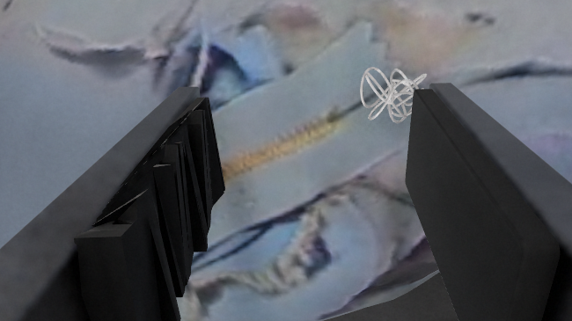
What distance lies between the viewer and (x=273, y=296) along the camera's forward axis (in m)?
0.135

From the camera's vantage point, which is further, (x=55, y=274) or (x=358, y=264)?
(x=358, y=264)

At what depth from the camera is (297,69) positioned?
0.403ft

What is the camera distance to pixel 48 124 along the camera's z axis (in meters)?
0.124

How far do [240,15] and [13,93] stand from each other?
6.5 cm

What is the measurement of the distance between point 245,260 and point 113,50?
2.65 inches

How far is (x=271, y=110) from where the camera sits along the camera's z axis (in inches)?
4.75

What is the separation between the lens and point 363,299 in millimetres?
148

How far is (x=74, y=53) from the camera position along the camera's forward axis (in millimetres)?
121

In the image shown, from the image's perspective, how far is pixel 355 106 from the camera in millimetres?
125

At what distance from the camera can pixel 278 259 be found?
13.0cm

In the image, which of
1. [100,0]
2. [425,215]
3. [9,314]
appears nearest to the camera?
[9,314]

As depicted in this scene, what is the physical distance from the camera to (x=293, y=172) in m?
0.123

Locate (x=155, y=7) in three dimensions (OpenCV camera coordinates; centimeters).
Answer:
(-3.4, -3.9, 11.9)

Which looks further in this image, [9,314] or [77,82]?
[77,82]

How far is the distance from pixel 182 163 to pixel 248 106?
0.059 m

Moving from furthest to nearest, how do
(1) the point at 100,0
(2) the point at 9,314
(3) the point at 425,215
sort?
(1) the point at 100,0 > (3) the point at 425,215 > (2) the point at 9,314

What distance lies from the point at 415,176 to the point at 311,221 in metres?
0.052

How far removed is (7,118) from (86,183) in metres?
0.095

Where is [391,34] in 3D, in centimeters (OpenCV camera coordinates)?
(2.9, -3.4, 12.5)

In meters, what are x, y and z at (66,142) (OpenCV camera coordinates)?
(-0.060, -0.005, 0.125)

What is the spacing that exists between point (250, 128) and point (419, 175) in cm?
5.5
